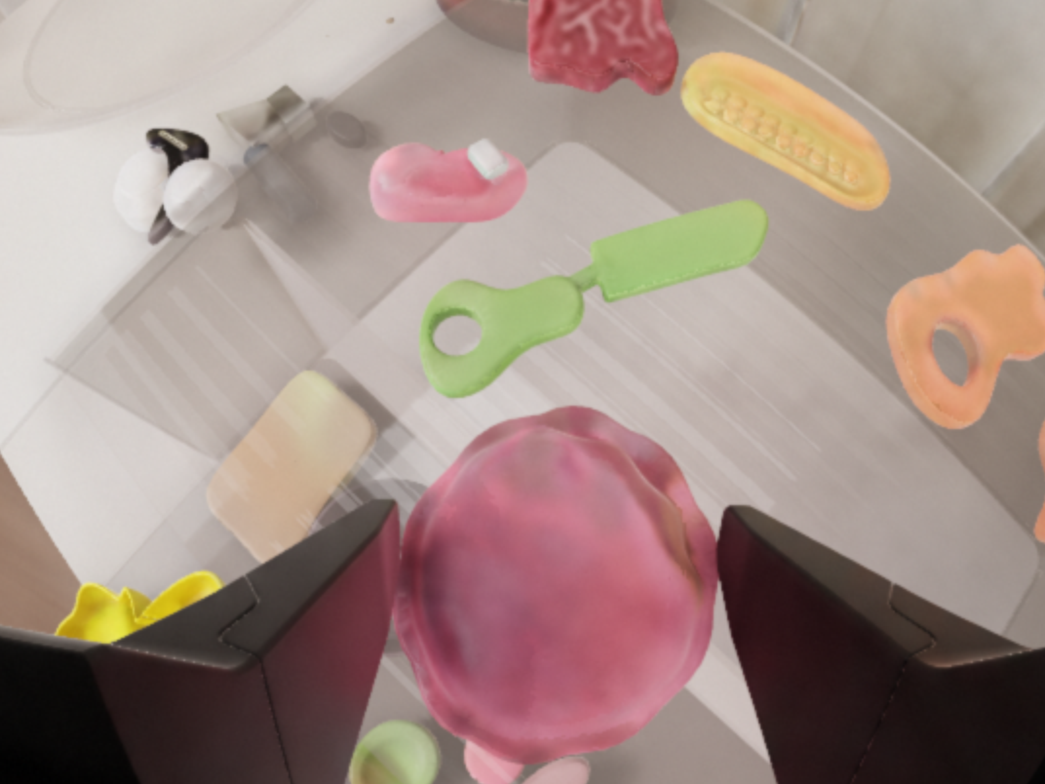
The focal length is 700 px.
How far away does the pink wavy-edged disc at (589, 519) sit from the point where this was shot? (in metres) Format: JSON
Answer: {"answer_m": 0.100}
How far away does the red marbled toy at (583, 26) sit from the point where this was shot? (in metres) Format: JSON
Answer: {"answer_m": 0.181}
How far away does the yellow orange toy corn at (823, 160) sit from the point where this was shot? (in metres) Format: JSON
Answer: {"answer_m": 0.168}
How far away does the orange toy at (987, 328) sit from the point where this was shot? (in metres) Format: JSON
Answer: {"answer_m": 0.152}
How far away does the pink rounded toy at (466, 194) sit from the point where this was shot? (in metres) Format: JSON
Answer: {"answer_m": 0.166}
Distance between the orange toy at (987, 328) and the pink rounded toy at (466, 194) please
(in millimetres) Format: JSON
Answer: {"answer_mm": 144}
